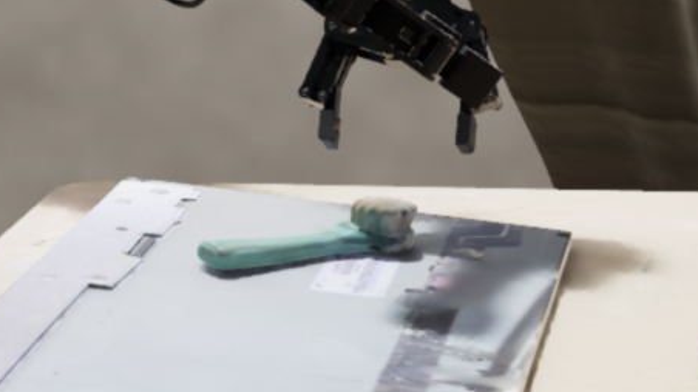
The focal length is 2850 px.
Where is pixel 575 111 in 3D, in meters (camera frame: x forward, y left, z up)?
(2.821, -0.225, 0.084)

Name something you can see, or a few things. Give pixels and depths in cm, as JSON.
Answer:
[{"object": "grey panel", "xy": [93, 340], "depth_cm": 138.1}, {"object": "green handled brush", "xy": [376, 219], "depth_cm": 156.9}]

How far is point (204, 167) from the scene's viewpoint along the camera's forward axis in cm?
351.1

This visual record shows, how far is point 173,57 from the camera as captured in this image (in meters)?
3.483

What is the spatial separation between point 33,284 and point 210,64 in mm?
2038

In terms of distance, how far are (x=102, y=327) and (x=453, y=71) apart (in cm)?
36.8

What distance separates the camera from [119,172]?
352.4cm

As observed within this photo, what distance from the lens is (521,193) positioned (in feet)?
5.891

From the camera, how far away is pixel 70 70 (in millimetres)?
3500

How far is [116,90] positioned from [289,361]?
2.151m

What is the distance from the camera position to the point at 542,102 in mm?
2811

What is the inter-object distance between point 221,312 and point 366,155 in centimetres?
204.7

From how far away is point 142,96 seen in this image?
137.73 inches

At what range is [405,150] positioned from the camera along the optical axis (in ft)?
11.416

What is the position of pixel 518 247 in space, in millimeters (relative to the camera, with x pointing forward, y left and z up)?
(1613, -96, -29)
